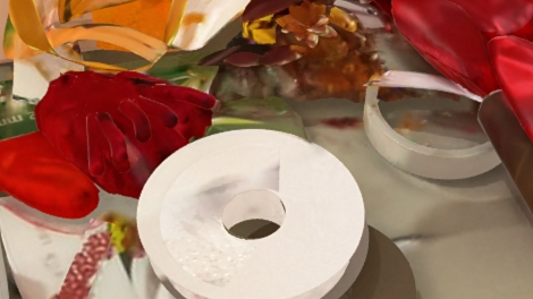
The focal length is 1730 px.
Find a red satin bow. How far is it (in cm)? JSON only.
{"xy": [473, 47], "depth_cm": 95.2}
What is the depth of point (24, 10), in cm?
96.8
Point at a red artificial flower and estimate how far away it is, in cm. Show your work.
Pixel: (94, 129)
Endpoints: (72, 162), (158, 77)
Size in the image = sqrt((158 - 72)^2 + (162 - 77)^2) = 121 px
Real size ≈ 6.7 cm
Depth = focal length * real size / size in the image = 1730 * 6.7 / 121 = 95.8 cm
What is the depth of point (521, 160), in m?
0.92
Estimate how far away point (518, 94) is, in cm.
93.7
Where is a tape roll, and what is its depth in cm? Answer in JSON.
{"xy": [404, 159], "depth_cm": 95.1}
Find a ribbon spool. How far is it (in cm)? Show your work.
Pixel: (309, 273)
Endpoints: (137, 227), (368, 227)
Size in the image = 368 - 137 = 231 px
Real size ≈ 11.5 cm
Depth = focal length * real size / size in the image = 1730 * 11.5 / 231 = 86.1 cm
